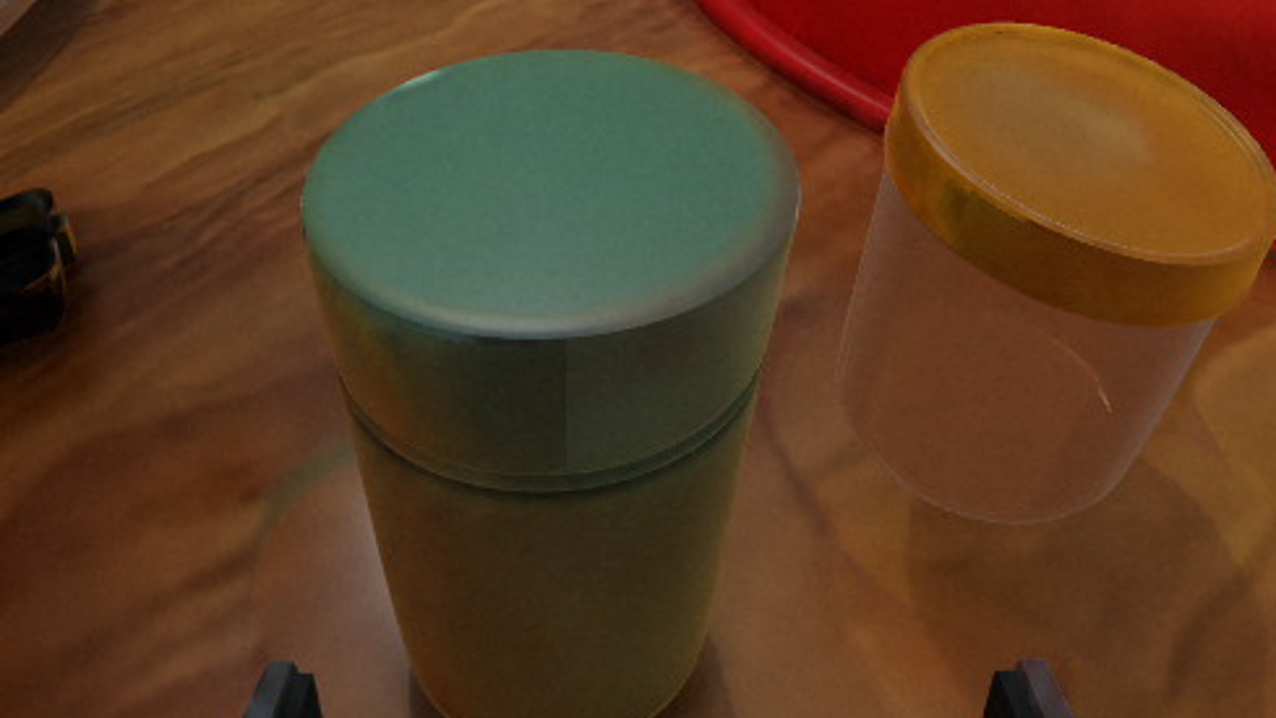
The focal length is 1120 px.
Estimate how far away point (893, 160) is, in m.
0.22
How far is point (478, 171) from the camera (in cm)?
14.1
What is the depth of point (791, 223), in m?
0.14
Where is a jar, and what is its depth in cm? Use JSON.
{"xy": [1018, 403], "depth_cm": 22.2}
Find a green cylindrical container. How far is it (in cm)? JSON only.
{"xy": [531, 573], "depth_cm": 16.1}
